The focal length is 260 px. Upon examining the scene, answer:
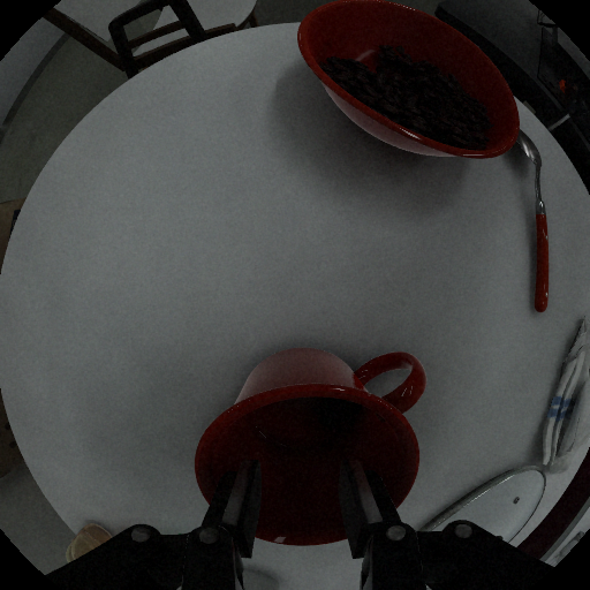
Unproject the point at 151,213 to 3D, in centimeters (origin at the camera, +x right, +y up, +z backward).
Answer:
(-10.2, 5.8, -15.9)

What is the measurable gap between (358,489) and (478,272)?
17.3 cm

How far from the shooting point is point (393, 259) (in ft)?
0.530

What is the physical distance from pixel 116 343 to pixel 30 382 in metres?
0.159

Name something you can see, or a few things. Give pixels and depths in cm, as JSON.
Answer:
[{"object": "spoon", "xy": [539, 285], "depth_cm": 15.4}]

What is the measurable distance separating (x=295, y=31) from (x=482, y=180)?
0.718 feet

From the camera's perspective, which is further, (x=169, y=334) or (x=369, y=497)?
(x=169, y=334)

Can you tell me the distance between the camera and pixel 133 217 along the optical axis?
0.521 feet

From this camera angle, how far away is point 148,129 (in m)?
0.157

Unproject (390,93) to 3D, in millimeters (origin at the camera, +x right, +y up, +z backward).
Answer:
(65, 138, -132)

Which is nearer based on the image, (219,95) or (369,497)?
(369,497)

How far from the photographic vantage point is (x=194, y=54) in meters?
0.155

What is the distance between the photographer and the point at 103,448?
0.164 metres

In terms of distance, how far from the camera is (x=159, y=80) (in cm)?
15.5

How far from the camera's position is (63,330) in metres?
0.161

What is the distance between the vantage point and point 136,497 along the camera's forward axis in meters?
0.165

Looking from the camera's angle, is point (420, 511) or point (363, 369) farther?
point (420, 511)

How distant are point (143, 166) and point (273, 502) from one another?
0.238 metres
